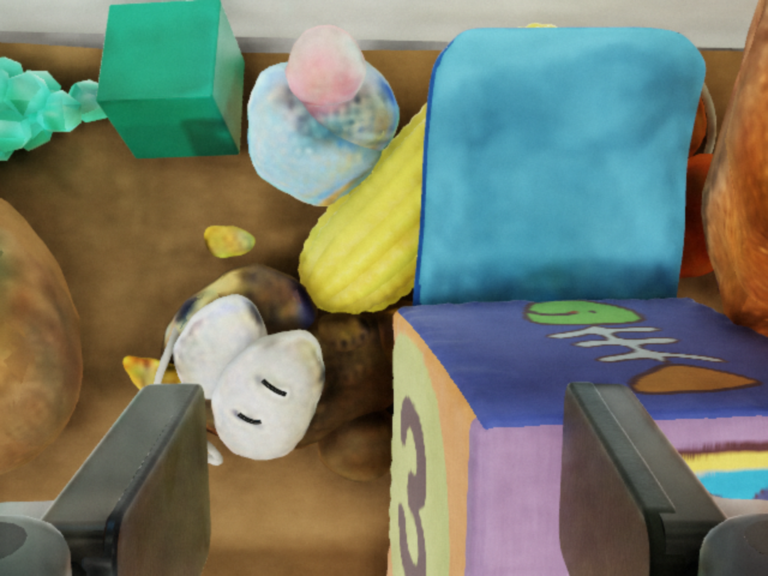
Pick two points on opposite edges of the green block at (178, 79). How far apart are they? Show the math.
Real span: about 3.9 cm
Opposite edges: (98, 79), (243, 79)
Span in pixels = 243 - 98 = 145 px
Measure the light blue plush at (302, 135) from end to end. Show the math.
Real span: about 3.8 cm
Opposite edges: (259, 175), (375, 68)
Span in pixels = sqrt((375 - 259)^2 + (175 - 68)^2) = 158 px
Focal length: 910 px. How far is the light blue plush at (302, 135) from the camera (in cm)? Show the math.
Distance = focal length * real span / span in pixels = 910 * 3.8 / 158 = 21.9 cm
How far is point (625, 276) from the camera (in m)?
0.22
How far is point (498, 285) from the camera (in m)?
0.22
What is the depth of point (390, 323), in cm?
22.4
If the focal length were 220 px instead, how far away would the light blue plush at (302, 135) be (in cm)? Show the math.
Distance = focal length * real span / span in pixels = 220 * 3.8 / 158 = 5.3 cm
